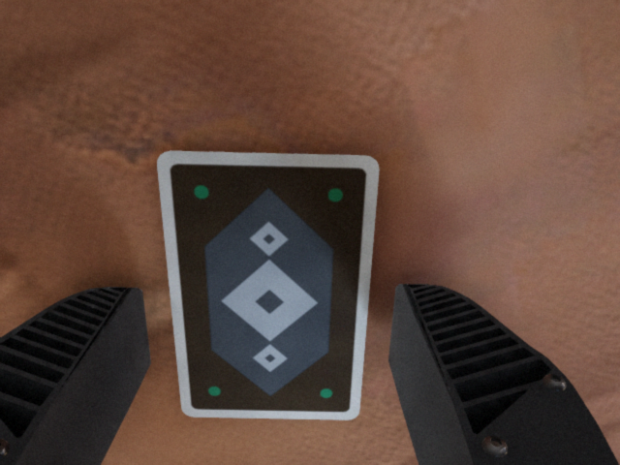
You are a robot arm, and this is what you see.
Operator: Estimate depth: the card seen at (231, 221).
A: 3in
B: 6in
Robot: B
Operator: Give the 3D distance separating point (376, 404) and point (48, 50).
A: 5in
B: 11in
Robot: A
Operator: Tell me the distance between the camera and point (48, 50).
A: 3in
B: 5in
Robot: B
Operator: Distance from camera to point (232, 96) minus distance to point (510, 383): what is it?
A: 2in
B: 1in
C: 3in
Robot: B
Operator: Find the depth of point (317, 215).
A: 5in
B: 4in
Robot: A
Operator: I want to know how far point (119, 34) is from the camera.
A: 3in
B: 5in
Robot: B
Operator: How far off is point (376, 404) from whoever took this picture?
A: 13in
B: 7in
Robot: B
Operator: At what distance from the camera does point (67, 7) appear?
A: 3in
B: 5in
Robot: B
